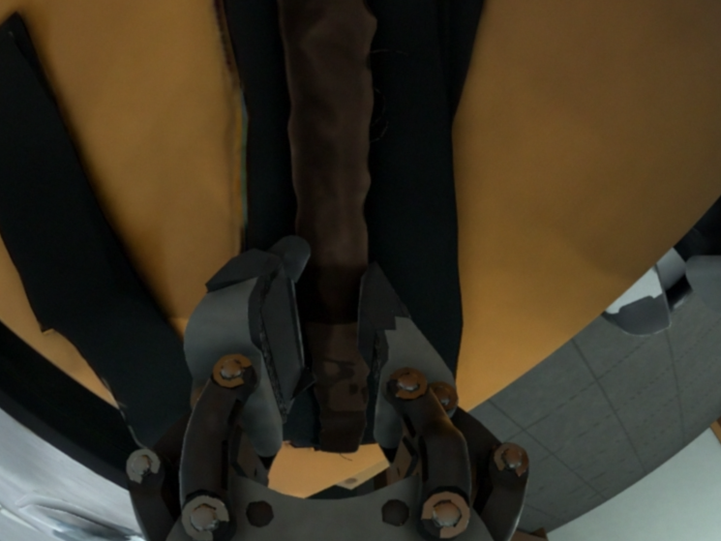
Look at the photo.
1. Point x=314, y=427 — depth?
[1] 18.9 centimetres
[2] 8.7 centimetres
[1] 18.9 centimetres
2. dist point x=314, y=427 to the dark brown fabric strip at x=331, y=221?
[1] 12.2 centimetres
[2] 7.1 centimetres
[1] 12.2 centimetres
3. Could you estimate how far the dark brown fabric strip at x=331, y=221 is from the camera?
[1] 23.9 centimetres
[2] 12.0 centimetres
[2] 12.0 centimetres
